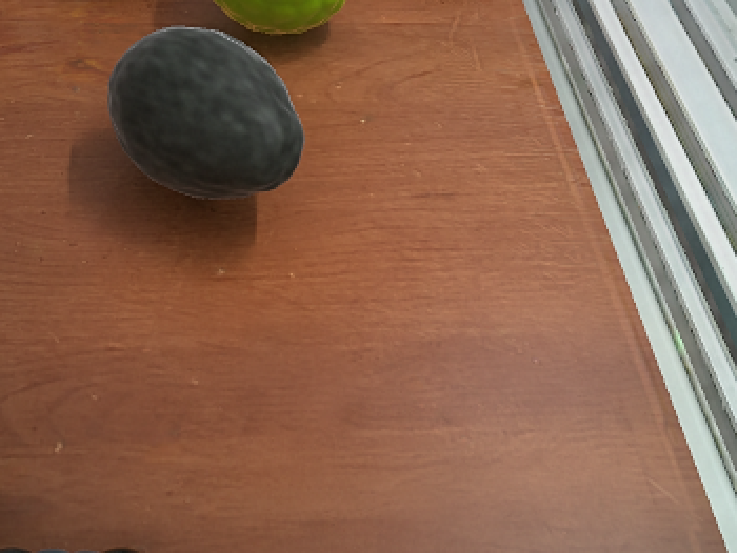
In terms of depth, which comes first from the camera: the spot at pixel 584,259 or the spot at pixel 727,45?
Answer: spot at pixel 584,259
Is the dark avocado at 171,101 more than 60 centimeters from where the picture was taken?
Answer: no
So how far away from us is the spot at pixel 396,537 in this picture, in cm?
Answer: 30.4
